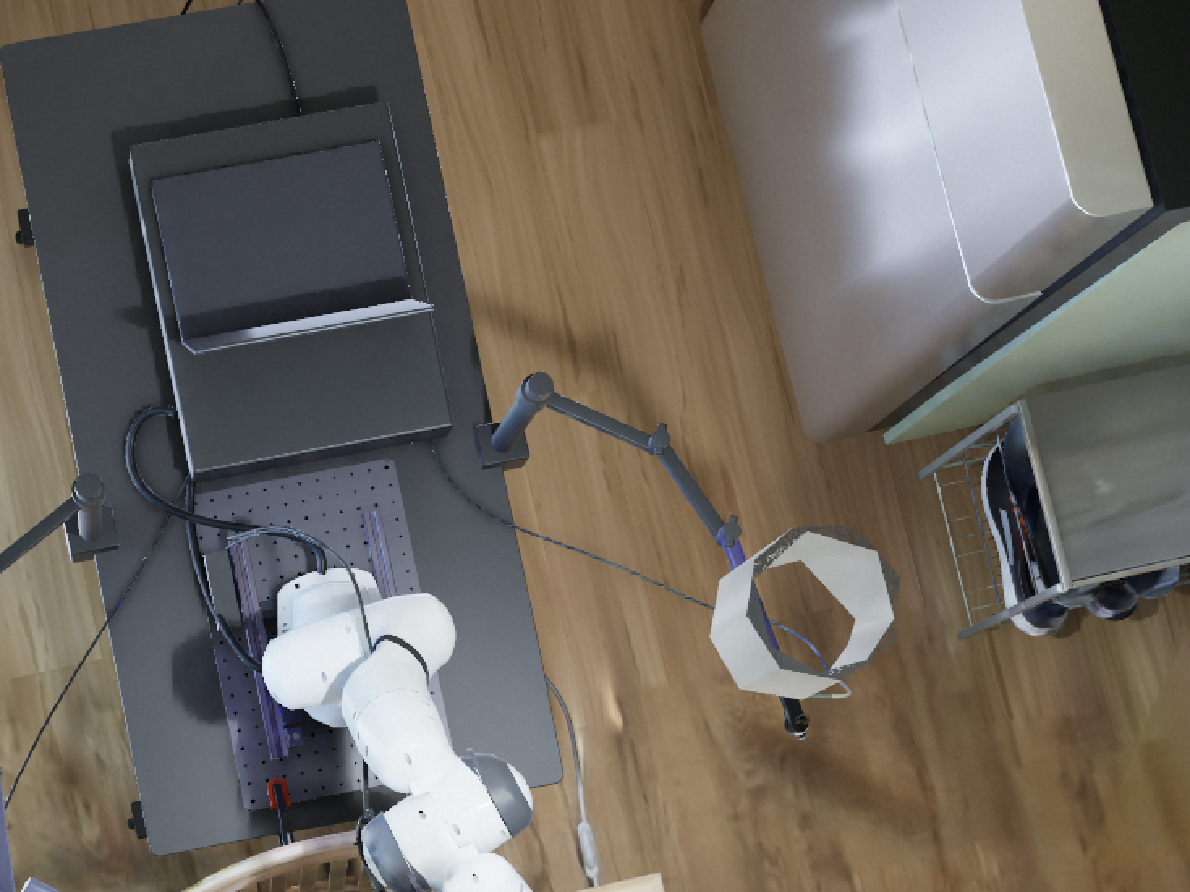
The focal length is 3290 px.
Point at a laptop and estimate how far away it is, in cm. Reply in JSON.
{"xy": [292, 277], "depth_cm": 462.8}
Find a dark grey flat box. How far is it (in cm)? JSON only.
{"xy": [225, 423], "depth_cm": 461.2}
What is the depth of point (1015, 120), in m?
3.998
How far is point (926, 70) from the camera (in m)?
4.310
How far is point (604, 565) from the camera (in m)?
5.511
